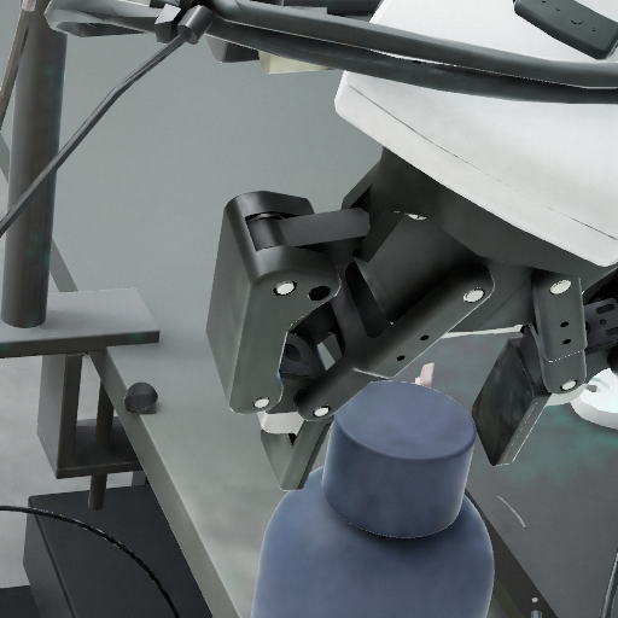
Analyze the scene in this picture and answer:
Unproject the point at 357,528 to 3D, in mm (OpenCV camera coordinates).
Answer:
(14, 64, 515)

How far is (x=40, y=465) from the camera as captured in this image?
91.91 inches

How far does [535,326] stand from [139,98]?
2.881 ft

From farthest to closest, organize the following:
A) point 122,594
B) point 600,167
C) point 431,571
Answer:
point 122,594, point 431,571, point 600,167

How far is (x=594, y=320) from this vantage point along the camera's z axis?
50.1 cm

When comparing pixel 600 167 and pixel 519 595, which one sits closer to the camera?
pixel 600 167

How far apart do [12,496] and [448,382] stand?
142.8 cm

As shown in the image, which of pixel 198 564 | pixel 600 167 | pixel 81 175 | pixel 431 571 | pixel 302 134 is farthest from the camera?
pixel 302 134

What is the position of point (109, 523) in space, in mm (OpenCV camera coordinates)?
(-198, 213, 1750)

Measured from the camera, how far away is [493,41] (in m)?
0.328

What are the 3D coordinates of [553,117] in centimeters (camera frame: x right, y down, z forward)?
(4.5, -3.5, 32.2)

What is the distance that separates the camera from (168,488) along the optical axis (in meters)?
0.912

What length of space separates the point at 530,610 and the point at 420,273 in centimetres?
39.1

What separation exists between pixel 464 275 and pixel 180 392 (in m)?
0.559

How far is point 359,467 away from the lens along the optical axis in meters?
0.504

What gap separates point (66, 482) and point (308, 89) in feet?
3.476

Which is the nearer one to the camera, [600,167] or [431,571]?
[600,167]

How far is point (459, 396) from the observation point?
3.012ft

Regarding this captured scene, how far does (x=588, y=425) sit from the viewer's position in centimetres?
91.1

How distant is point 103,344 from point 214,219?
7.32 inches

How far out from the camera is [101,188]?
3.876 feet

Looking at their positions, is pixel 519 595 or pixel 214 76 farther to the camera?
pixel 214 76

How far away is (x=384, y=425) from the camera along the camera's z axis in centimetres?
51.1
